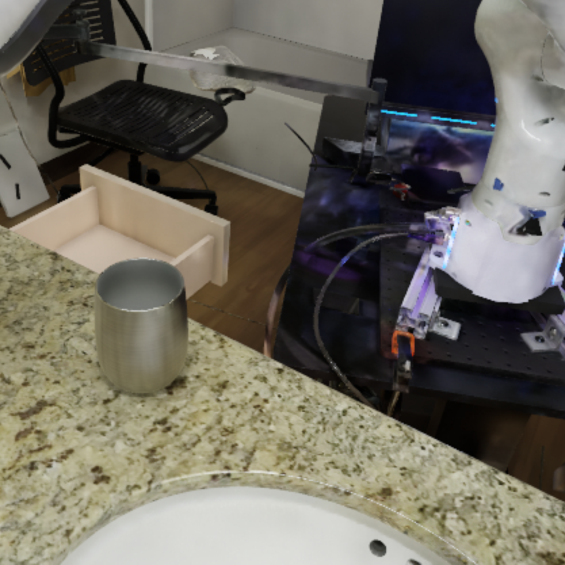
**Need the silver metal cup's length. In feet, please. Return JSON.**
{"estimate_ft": 0.4}

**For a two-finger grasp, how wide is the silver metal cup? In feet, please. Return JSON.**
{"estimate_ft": 0.3}

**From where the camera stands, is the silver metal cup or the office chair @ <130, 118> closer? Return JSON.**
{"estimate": "silver metal cup"}

